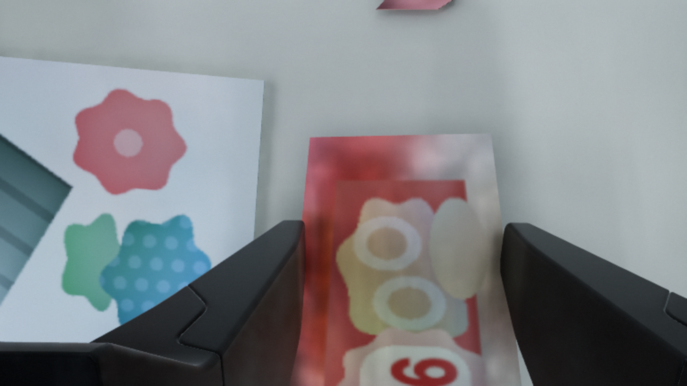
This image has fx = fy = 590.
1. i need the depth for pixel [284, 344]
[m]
About 0.089m.
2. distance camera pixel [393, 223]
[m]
About 0.109m.
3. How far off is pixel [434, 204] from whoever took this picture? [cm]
About 10.9cm.
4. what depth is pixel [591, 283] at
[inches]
About 3.1in.
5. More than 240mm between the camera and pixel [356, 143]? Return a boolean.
False
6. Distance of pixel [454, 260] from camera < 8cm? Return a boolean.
False
